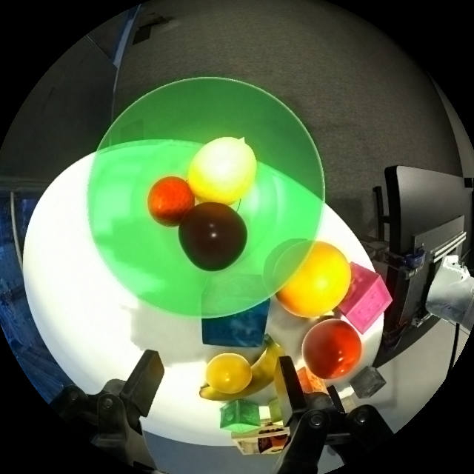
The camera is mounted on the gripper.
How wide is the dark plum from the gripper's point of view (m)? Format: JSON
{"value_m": 0.049}
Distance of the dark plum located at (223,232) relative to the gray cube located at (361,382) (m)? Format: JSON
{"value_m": 0.406}
